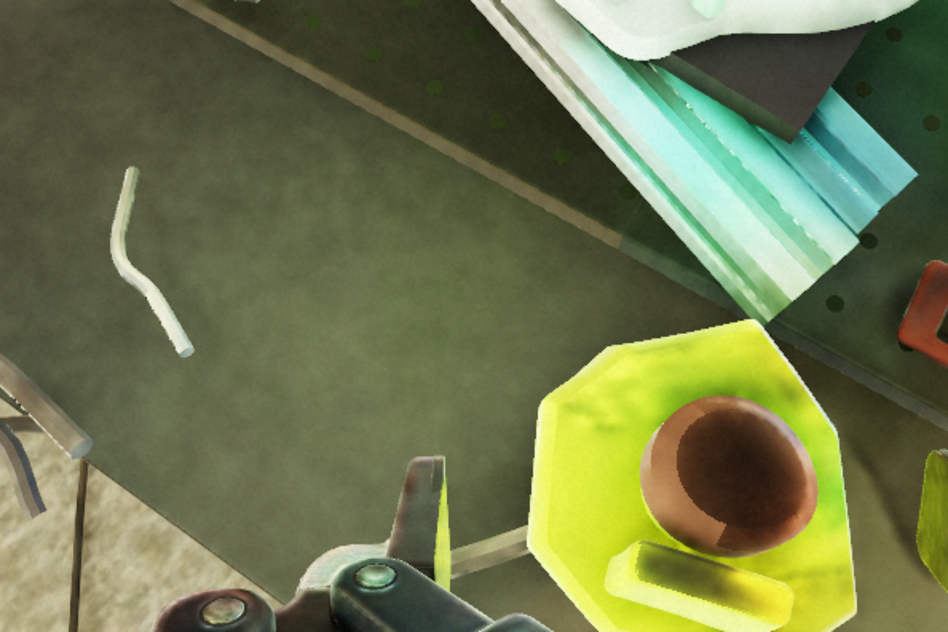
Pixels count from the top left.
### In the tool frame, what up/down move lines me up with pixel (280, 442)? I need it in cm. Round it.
Shift 4 cm down.

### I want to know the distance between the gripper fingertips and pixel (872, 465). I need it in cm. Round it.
Distance is 14 cm.

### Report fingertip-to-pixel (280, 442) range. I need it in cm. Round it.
The gap is 15 cm.

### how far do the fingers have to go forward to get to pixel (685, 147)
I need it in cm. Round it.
It's 11 cm.

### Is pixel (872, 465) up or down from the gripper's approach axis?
It's down.

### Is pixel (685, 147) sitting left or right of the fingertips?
Pixel (685, 147)? right.

